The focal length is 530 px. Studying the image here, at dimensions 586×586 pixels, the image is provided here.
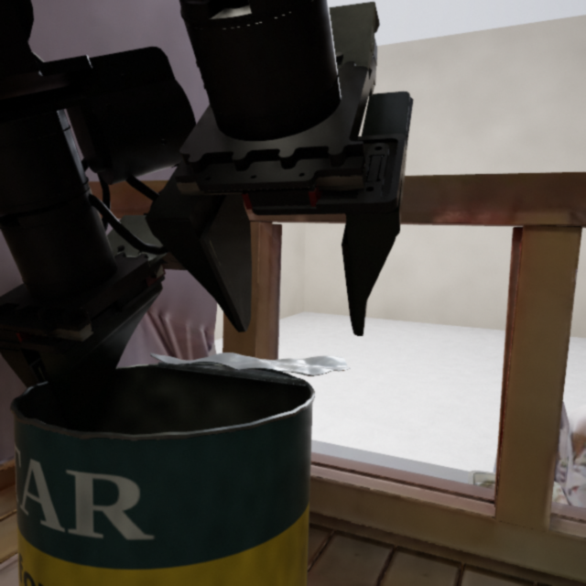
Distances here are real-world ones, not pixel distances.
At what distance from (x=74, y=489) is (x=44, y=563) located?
1.79 inches

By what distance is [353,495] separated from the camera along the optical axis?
0.647 m

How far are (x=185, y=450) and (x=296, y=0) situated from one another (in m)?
0.189

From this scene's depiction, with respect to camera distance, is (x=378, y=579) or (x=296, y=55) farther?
(x=378, y=579)

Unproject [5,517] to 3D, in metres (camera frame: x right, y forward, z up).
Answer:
(-0.384, 0.704, -0.301)

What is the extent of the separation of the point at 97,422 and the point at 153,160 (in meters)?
0.182

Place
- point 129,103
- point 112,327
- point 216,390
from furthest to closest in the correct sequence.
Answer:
point 216,390 > point 112,327 > point 129,103

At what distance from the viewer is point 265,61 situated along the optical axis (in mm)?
195

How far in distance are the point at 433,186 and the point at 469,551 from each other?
0.409 metres

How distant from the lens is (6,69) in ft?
0.881

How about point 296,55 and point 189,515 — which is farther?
point 189,515

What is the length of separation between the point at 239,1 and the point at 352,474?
0.603 meters

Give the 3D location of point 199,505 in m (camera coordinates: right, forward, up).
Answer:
(-0.043, 0.242, -0.098)

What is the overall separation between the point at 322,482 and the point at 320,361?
331mm

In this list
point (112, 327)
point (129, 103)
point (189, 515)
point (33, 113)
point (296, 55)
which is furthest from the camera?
point (112, 327)

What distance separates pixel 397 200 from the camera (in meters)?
0.205

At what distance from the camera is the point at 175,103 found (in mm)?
326

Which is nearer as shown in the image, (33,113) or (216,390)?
(33,113)

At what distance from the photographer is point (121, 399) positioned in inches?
15.18

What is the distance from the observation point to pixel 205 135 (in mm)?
232

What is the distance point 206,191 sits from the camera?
22.6cm

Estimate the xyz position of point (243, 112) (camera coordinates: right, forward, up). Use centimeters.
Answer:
(-2.0, 21.1, 7.3)

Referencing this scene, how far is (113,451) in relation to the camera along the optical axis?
0.770 ft
